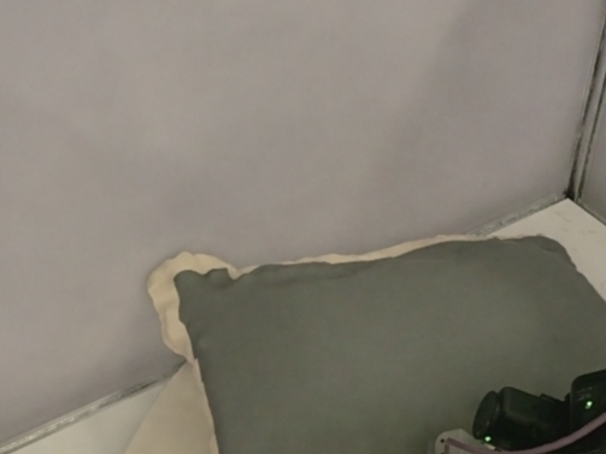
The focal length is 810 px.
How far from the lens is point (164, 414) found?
3.799 ft

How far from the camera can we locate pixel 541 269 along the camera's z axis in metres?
1.16

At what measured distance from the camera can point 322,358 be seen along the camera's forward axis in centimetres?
100.8

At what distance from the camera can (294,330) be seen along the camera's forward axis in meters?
1.03

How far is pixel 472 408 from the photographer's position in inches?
40.55

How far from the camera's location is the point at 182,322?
1.12 meters

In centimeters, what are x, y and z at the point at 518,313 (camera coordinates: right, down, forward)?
(28.6, 11.6, 108.8)

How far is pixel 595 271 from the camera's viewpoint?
1409 mm

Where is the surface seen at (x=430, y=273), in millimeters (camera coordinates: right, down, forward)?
(175, 65, 1125)

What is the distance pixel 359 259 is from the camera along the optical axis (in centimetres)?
128.0

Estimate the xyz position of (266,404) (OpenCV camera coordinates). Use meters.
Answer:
(-0.045, 0.215, 0.977)

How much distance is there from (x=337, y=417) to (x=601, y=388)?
0.30m

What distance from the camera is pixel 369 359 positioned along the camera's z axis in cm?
101.9

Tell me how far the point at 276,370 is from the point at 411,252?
0.36 metres
